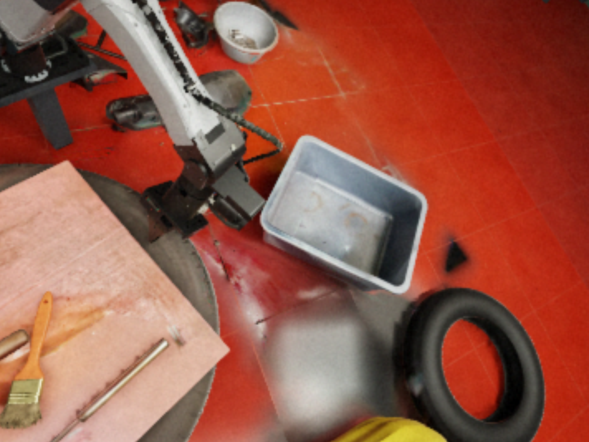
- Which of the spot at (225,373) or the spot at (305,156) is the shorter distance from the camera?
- That would be the spot at (225,373).
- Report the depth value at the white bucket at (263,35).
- It's roughly 1.18 metres from the lens.
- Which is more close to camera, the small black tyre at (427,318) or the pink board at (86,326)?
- the pink board
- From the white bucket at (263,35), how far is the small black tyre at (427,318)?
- It comes to 0.99 metres.
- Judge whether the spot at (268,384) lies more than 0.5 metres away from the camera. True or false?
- True
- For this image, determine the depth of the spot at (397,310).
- 1.01 metres, roughly.
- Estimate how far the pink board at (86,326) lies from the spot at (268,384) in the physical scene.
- It comes to 0.43 metres.
